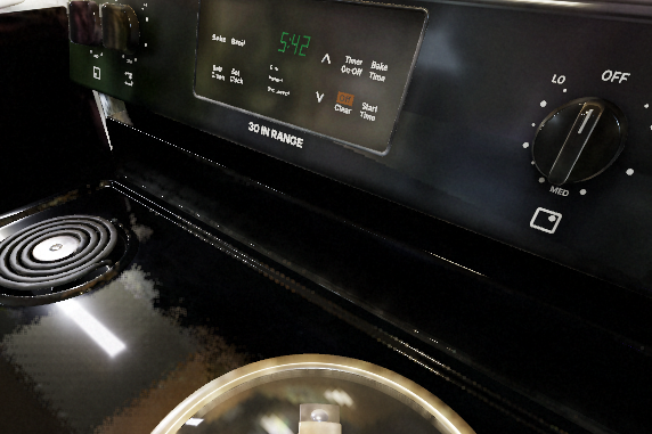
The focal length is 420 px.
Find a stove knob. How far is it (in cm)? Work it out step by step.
Pixel: (602, 129)
Edge pixels: (551, 111), (607, 167)
Apparent span = sqrt((607 - 551)^2 + (167 - 111)^2) = 79 px
True span: about 4.5 cm
Depth = focal length * true span / apparent span = 420 * 4.5 / 79 = 23.9 cm
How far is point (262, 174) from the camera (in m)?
0.49
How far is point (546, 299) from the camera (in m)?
0.33
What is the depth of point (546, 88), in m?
0.25
